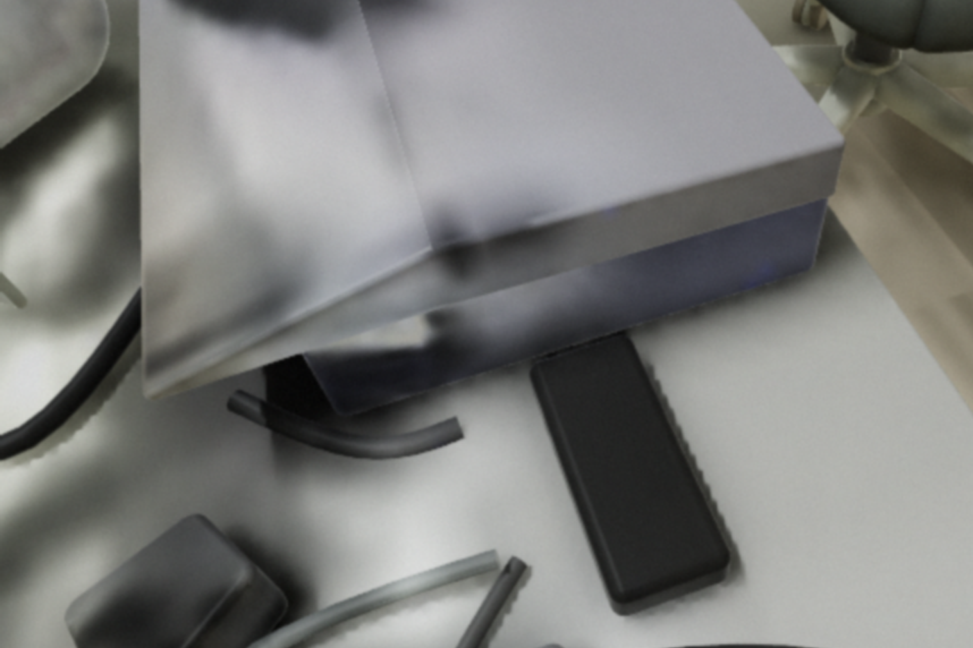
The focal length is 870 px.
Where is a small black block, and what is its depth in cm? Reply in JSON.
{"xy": [659, 536], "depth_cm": 16.8}
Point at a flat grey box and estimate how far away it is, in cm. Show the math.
Position in the image: (344, 144)
Edge pixels: (139, 131), (834, 125)
Size in pixels = √((834 - 139)² + (131 - 125)²) = 695 px
Physical size ≈ 16.3 cm
Depth = focal length · physical size / size in pixels = 870 · 16.3 / 695 = 20.4 cm
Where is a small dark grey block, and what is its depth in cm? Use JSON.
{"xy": [161, 623], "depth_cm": 15.8}
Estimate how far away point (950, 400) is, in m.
0.196
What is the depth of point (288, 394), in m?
0.210
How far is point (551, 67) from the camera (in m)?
0.194
